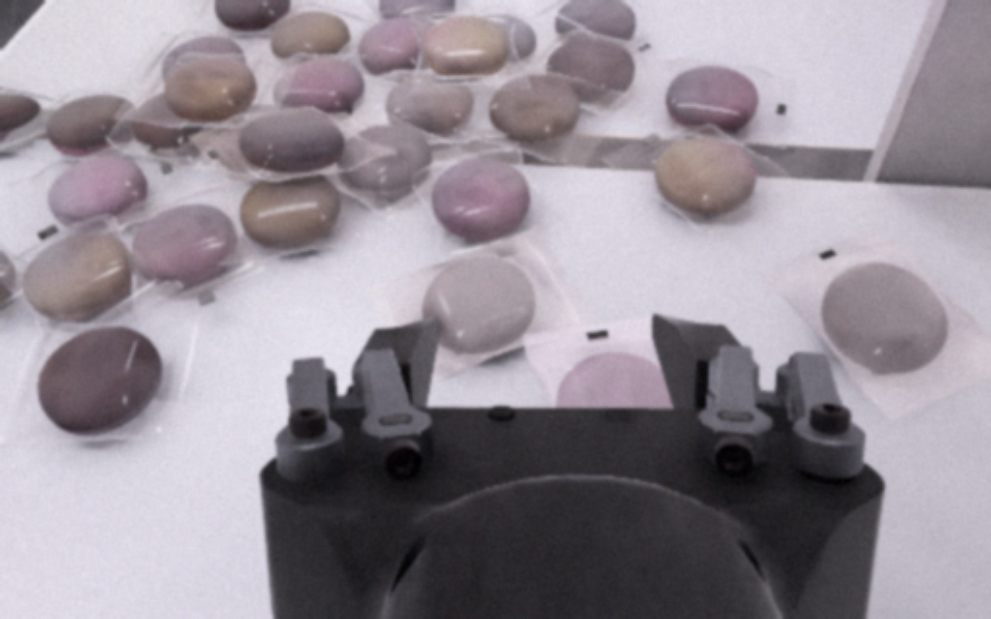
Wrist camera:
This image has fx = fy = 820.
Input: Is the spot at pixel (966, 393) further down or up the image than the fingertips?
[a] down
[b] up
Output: [a] down
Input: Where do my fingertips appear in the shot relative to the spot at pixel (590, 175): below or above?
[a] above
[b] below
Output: [b] below
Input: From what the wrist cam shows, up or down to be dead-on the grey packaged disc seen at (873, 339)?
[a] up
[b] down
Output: [b] down
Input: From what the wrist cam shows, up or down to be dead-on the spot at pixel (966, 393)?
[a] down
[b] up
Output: [a] down
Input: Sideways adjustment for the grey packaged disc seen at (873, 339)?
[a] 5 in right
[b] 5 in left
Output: [a] 5 in right
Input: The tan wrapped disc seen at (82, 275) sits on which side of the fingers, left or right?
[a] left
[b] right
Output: [a] left
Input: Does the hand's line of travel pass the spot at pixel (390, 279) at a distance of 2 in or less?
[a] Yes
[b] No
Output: [b] No
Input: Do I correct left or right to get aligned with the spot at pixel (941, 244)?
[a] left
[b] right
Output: [b] right
